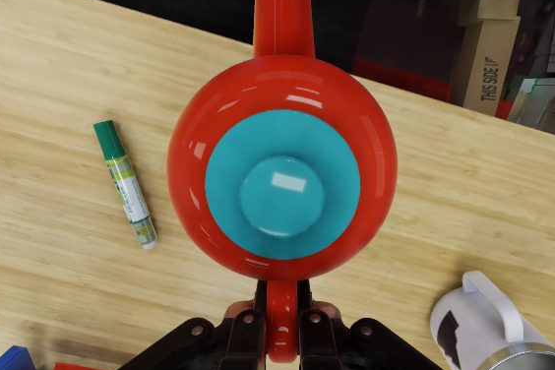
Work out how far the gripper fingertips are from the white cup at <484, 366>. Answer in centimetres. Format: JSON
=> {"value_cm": 22}
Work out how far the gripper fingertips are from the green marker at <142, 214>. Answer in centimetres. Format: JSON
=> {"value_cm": 20}
